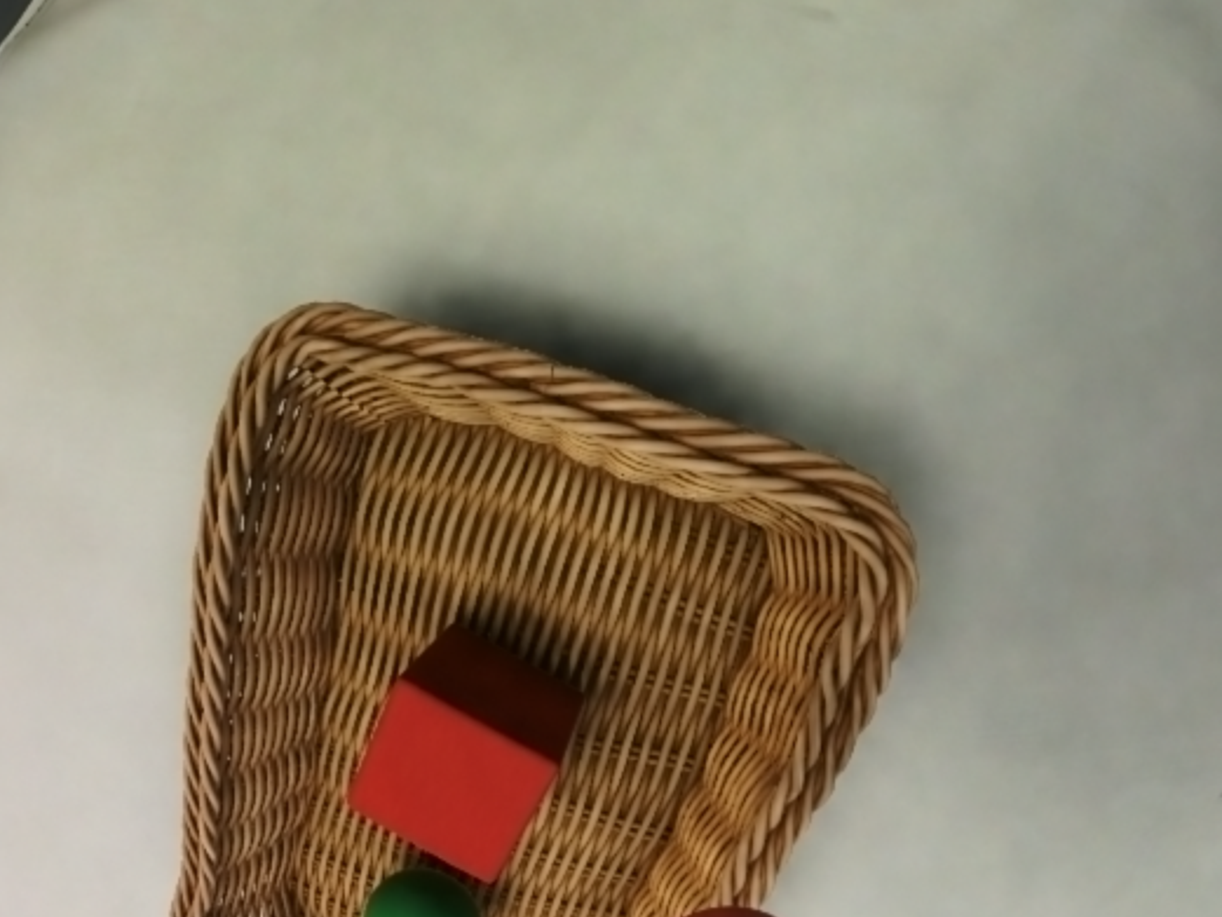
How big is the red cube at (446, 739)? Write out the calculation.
True span ≈ 5.0 cm
Edges: (384, 705), (546, 794)
Span in pixels = √((546 - 384)² + (794 - 705)²) = 185 px
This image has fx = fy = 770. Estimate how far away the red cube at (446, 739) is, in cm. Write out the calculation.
Depth = focal length · true span / span in pixels = 770 · 5.0 / 185 = 20.8 cm
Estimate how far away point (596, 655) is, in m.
0.244
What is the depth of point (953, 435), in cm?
23.8
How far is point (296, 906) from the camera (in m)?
0.281
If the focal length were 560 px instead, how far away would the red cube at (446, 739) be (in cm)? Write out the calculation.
Depth = focal length · true span / span in pixels = 560 · 5.0 / 185 = 15.1 cm
